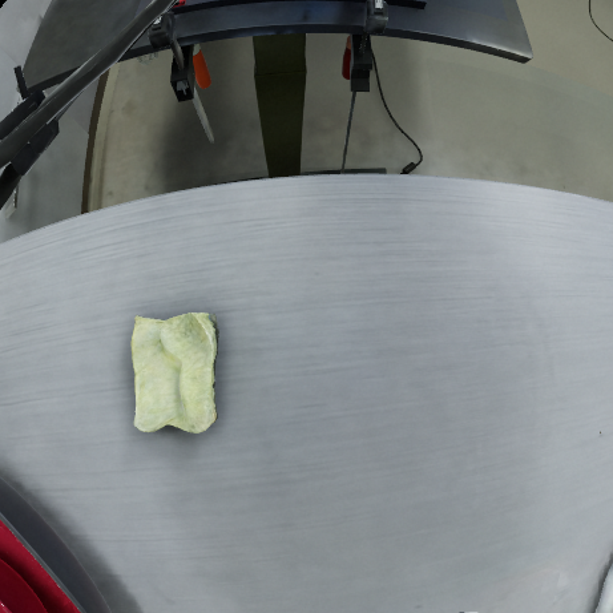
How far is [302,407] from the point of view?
210 millimetres

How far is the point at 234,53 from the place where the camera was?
3.778 feet

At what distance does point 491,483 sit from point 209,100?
1351mm

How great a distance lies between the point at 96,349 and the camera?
0.208m

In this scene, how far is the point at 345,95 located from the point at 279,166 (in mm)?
518

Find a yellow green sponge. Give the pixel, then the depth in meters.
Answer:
(178, 400), 0.196 meters

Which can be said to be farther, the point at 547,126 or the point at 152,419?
the point at 547,126

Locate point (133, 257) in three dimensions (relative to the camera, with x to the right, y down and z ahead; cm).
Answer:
(-10.6, -3.3, 21.0)

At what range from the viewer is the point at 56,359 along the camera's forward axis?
20.7 centimetres

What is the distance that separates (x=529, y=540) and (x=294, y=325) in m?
0.251

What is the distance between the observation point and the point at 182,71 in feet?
1.108

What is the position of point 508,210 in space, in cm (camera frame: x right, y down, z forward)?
(13.1, -7.0, 21.8)

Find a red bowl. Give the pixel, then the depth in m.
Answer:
(37, 603), 0.169 m

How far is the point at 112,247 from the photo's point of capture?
8.28 inches

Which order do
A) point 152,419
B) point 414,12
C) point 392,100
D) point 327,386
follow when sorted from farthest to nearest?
point 392,100 → point 414,12 → point 327,386 → point 152,419

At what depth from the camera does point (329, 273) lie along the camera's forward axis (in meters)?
0.213

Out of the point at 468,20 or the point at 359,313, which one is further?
the point at 468,20

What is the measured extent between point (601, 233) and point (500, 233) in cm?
10.1

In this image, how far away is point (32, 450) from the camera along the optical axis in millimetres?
204
